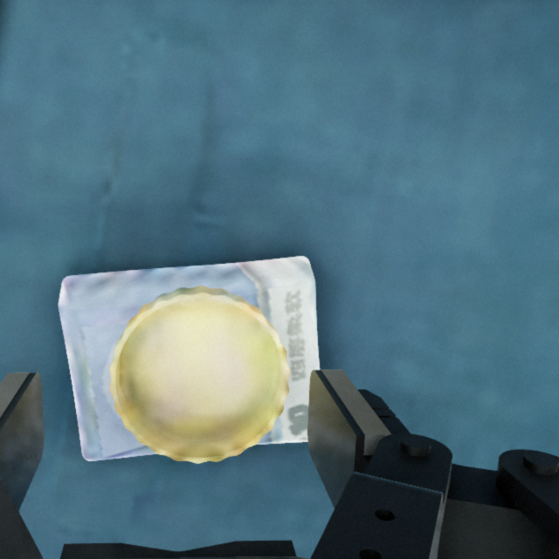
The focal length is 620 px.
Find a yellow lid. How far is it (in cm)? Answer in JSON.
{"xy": [214, 364], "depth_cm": 17.3}
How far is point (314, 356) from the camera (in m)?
0.175
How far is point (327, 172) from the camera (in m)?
0.187
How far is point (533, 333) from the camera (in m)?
0.199
